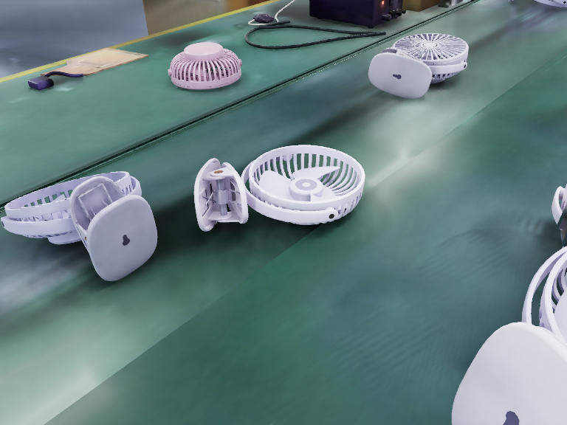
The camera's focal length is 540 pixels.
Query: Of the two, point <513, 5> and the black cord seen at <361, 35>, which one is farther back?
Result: Point <513, 5>
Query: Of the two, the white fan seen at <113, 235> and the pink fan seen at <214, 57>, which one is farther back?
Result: The pink fan
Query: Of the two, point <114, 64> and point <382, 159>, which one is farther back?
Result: Point <114, 64>
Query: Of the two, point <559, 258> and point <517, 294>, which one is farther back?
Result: Point <517, 294>
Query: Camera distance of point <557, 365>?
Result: 27.4 centimeters
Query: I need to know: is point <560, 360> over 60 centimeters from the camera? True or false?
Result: False
